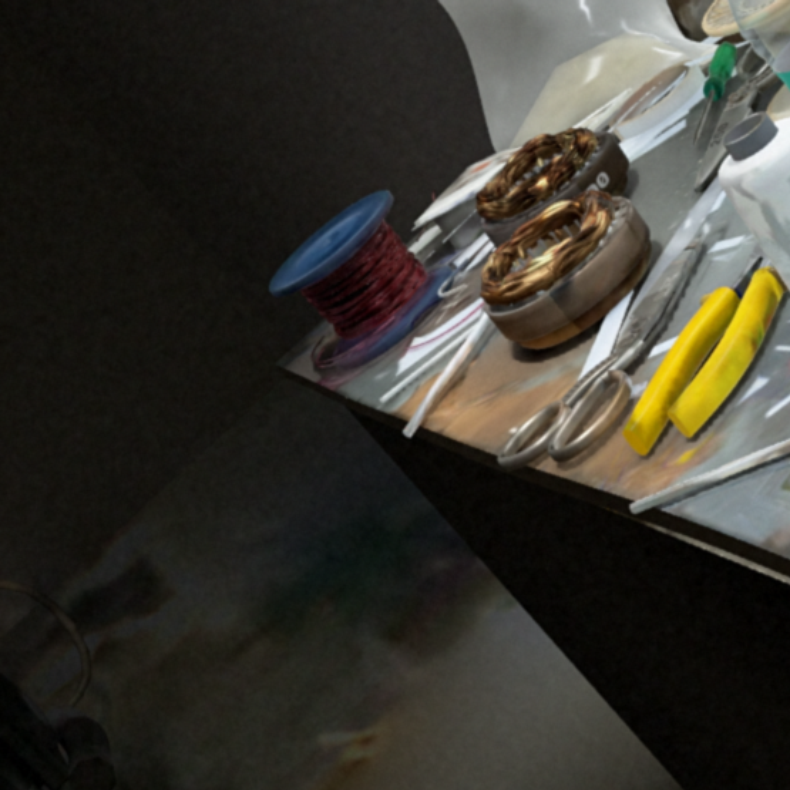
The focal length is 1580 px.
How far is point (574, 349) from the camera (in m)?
1.134
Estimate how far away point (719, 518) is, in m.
0.811
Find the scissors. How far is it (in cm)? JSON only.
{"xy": [564, 423], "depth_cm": 100.2}
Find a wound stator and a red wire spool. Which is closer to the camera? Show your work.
Wound stator: at (574, 258), depth ≈ 111.0 cm
Red wire spool: at (345, 265), depth ≈ 140.3 cm
Compare the depths: 111.0 < 140.3
Closer: wound stator
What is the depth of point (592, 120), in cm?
154.7
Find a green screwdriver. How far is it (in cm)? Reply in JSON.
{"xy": [718, 71], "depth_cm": 137.1}
